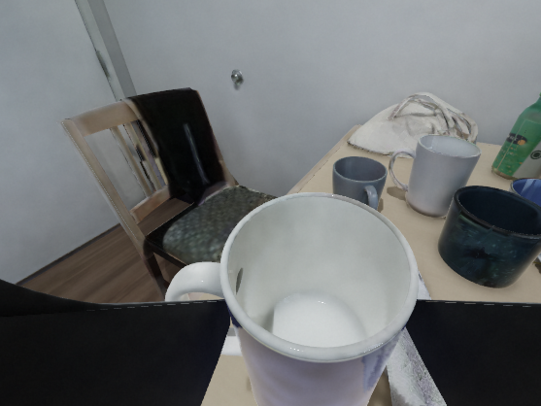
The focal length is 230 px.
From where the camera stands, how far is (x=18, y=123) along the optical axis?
3.790ft

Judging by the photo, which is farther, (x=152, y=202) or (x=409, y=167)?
(x=152, y=202)

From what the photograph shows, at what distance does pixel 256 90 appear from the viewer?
0.949 m

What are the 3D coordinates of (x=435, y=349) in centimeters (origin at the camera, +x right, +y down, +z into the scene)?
(5.3, 4.5, 7.4)

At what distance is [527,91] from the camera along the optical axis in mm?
474

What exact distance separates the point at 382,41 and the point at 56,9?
1.434 meters

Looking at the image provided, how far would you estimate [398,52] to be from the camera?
585mm

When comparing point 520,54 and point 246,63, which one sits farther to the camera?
point 246,63

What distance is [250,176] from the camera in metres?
1.285

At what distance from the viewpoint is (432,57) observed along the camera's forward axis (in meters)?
0.546

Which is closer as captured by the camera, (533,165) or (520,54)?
(533,165)

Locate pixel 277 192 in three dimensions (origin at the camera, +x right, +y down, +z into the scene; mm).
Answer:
(54, -77, 1233)

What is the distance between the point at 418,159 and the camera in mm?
352

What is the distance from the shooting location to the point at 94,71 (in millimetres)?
1270

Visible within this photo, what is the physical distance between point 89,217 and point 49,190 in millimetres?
249

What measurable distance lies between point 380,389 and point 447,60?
0.748m

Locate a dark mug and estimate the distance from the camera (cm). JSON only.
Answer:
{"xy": [477, 215], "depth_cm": 31.7}

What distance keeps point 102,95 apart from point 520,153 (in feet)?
5.801

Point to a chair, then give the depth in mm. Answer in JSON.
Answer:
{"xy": [209, 220], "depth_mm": 907}

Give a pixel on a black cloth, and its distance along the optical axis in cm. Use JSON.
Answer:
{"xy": [185, 118], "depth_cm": 91.1}
